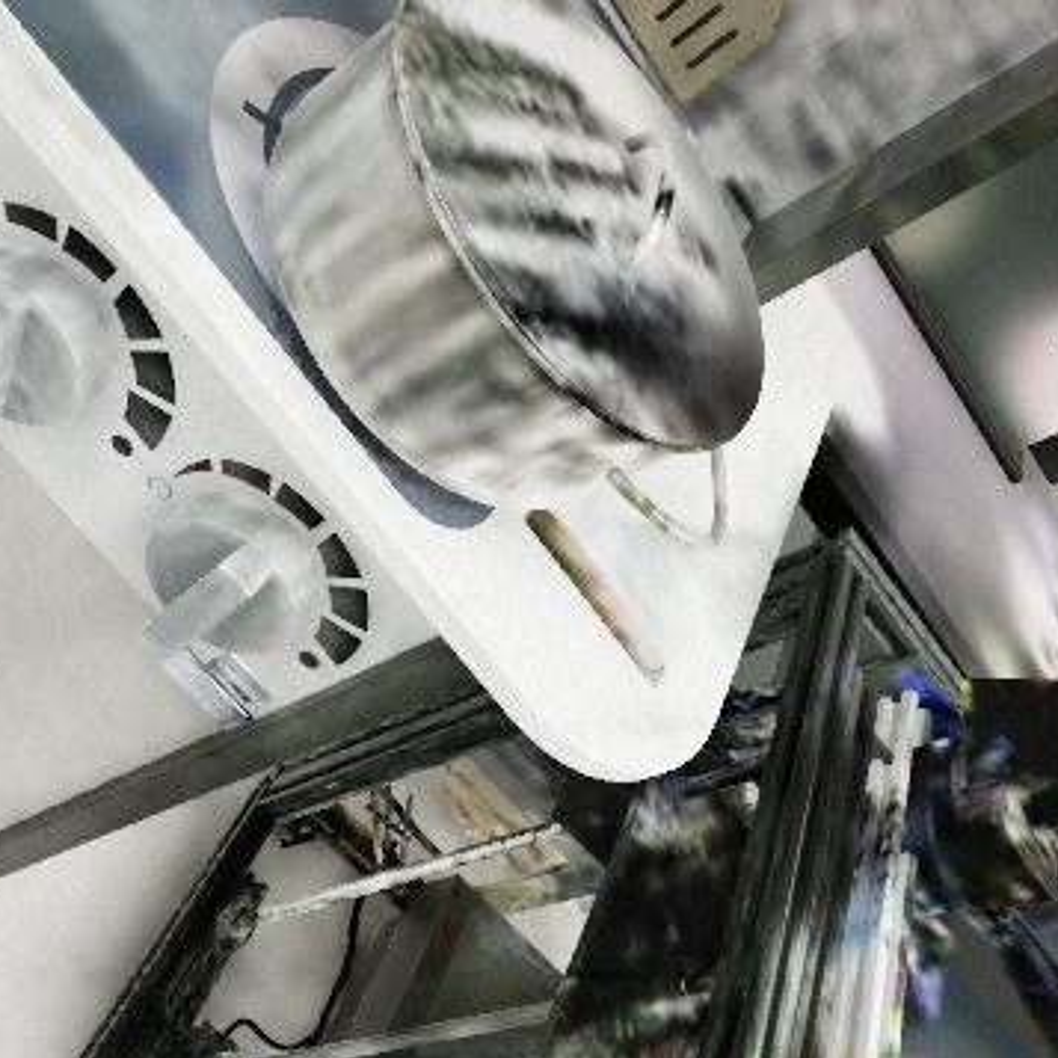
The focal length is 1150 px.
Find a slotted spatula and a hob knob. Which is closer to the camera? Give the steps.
Slotted spatula: pixel (683, 78), depth ≈ 43.5 cm
Hob knob: pixel (211, 543), depth ≈ 26.9 cm
Compare the depths: 26.9 < 43.5
Answer: hob knob
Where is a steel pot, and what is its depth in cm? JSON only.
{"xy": [366, 274], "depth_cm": 22.3}
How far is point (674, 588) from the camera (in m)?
0.326
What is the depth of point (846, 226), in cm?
37.7
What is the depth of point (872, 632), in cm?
55.1
